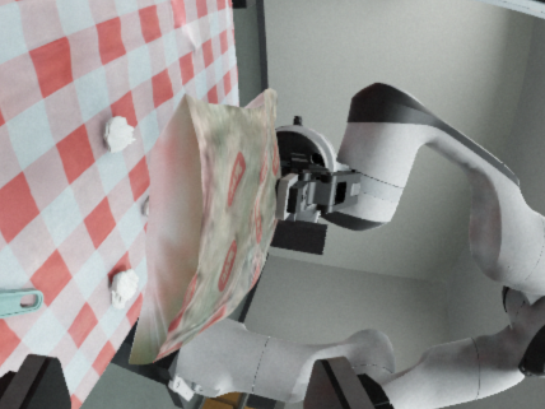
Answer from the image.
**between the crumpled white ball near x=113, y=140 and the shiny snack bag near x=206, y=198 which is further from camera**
I think the crumpled white ball.

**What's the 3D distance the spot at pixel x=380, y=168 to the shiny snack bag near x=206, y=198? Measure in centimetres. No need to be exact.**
It's about 33 cm.

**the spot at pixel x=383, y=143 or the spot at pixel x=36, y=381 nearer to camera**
I'd say the spot at pixel x=36, y=381.

